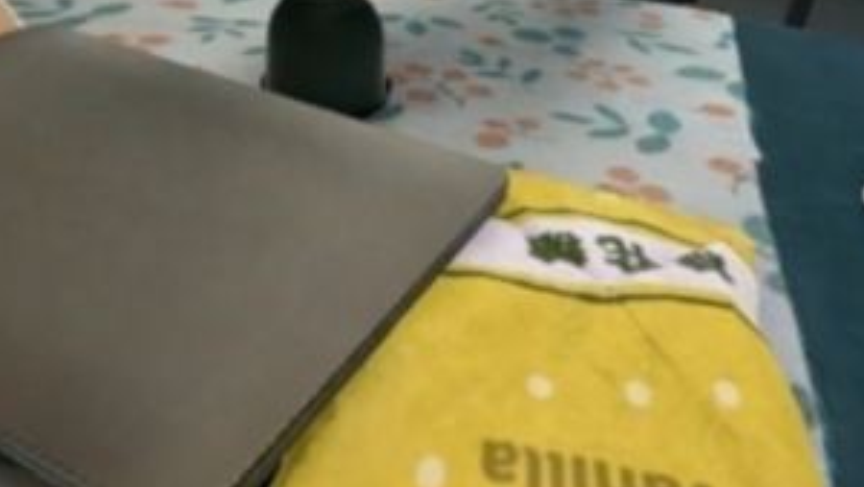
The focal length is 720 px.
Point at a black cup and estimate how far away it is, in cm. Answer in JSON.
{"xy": [321, 47], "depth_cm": 42.2}
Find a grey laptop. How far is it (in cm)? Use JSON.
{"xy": [154, 367], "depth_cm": 21.1}
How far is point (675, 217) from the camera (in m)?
0.35
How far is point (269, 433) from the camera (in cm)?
19.5
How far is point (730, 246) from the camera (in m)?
0.33
